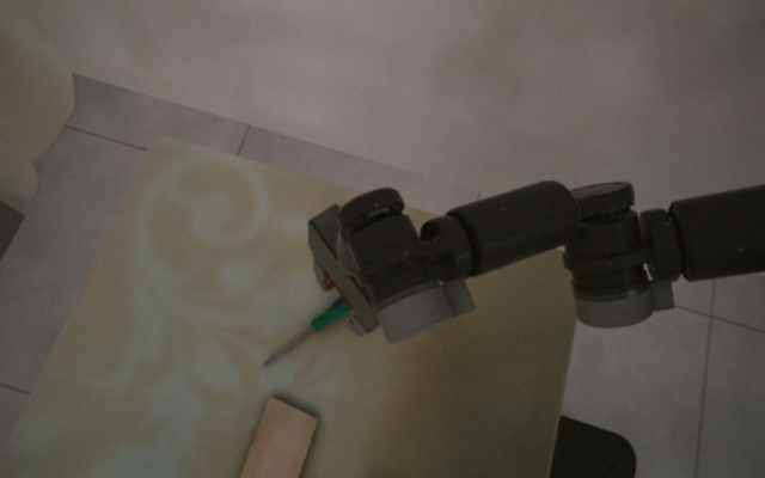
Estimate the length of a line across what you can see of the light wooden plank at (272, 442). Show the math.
True size: about 8.2 cm
Edge pixels: (254, 436), (305, 455)
Size in the image = sqrt((305 - 254)^2 + (455 - 436)^2) = 54 px
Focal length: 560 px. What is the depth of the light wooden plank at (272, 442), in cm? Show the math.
Depth = focal length * true size / size in the image = 560 * 8.2 / 54 = 85.0 cm
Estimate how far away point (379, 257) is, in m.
0.451
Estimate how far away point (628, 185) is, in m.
0.542
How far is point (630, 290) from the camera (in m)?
0.544
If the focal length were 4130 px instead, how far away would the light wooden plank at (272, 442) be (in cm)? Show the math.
Depth = focal length * true size / size in the image = 4130 * 8.2 / 54 = 627.1 cm
